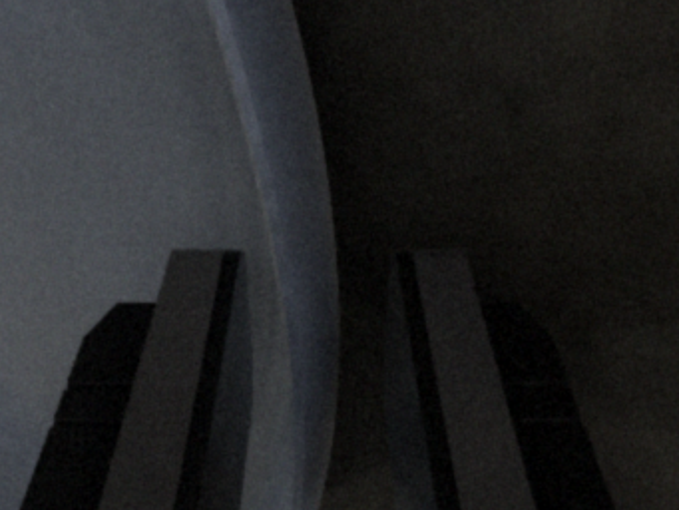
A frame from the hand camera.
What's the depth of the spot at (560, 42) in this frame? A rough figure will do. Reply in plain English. 7 centimeters, roughly.
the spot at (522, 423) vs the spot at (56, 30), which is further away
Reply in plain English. Probably the spot at (56, 30).
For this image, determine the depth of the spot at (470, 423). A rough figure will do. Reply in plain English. The spot at (470, 423) sits about 6 centimeters away.
